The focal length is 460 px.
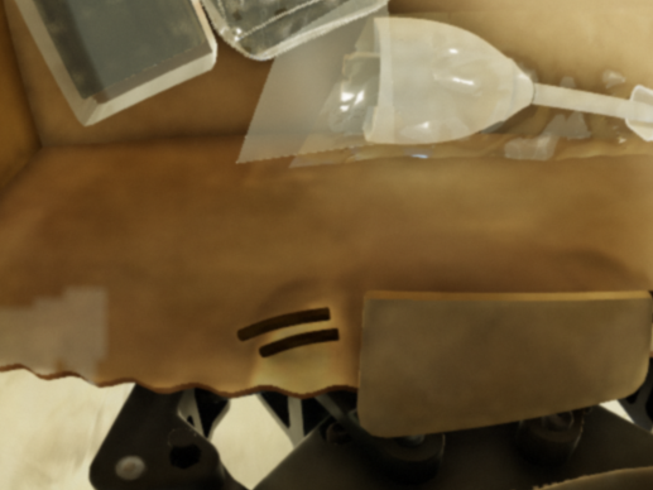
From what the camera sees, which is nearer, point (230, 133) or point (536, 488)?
point (536, 488)

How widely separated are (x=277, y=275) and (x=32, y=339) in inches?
2.17

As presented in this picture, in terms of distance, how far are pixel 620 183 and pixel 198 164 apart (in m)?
0.129

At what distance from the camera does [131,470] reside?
0.070 metres

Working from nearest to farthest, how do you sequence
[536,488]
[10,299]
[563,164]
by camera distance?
[536,488], [10,299], [563,164]

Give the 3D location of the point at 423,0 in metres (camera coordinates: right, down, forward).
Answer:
(0.028, -0.069, 0.118)

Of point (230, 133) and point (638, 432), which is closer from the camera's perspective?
point (638, 432)

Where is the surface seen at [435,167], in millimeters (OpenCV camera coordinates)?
(31, -22, 129)

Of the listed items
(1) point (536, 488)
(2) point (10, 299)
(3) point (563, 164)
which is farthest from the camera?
(3) point (563, 164)

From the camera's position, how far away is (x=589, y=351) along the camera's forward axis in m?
0.069

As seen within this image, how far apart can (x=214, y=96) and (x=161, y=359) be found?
3.42 inches

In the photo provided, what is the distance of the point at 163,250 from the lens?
10.4 centimetres

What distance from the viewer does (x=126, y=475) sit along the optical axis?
0.069 m

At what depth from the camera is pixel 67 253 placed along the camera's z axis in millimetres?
103

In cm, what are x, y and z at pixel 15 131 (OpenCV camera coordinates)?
(-10.5, -3.6, 12.9)

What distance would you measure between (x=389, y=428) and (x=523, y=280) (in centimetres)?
4.6

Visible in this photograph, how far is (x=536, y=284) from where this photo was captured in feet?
0.311

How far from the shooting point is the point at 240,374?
0.262 feet

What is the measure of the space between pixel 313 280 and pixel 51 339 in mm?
57

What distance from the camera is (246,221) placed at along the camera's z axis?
0.112 m

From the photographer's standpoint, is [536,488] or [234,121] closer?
[536,488]

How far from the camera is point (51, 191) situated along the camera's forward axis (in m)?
0.123
